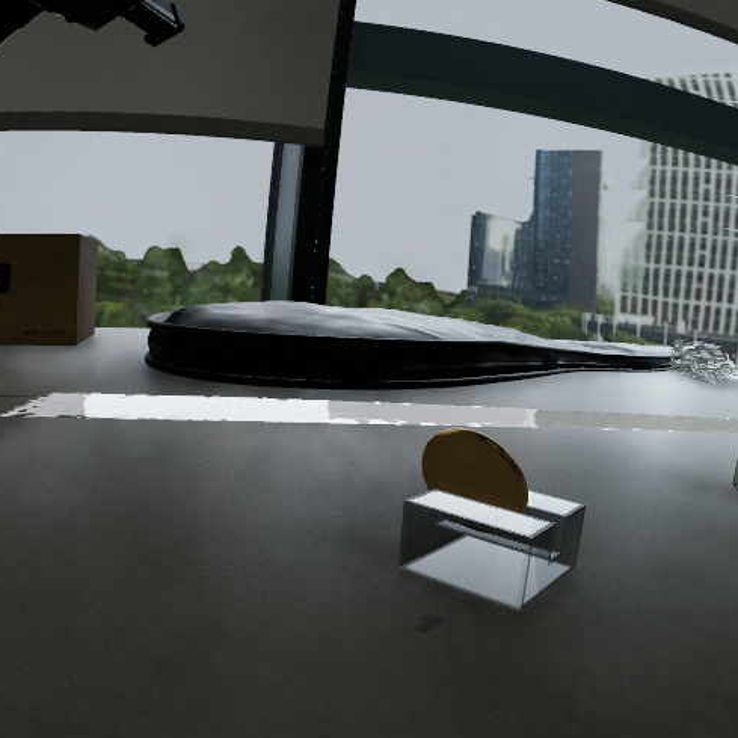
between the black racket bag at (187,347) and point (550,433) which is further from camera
black racket bag at (187,347)
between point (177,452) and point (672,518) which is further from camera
point (177,452)
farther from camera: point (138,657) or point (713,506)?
point (713,506)
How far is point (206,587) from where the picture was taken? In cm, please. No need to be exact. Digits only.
12
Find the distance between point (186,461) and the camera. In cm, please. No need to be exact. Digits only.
20
